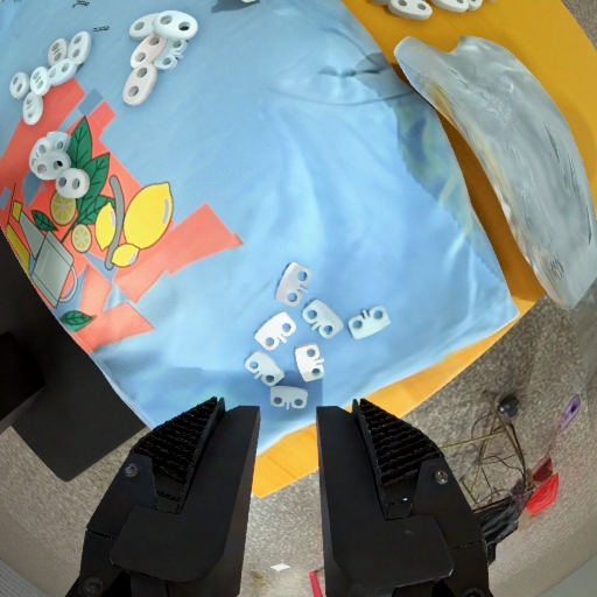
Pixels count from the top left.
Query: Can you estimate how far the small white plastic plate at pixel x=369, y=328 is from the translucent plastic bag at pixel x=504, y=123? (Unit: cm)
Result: I'd say 10.1 centimeters.
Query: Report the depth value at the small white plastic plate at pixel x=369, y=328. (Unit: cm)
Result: It's 13.4 centimeters away.
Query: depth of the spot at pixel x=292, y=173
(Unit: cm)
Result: 12.0 centimeters or so.
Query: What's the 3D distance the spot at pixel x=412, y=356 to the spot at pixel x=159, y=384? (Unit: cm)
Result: roughly 12.9 centimeters
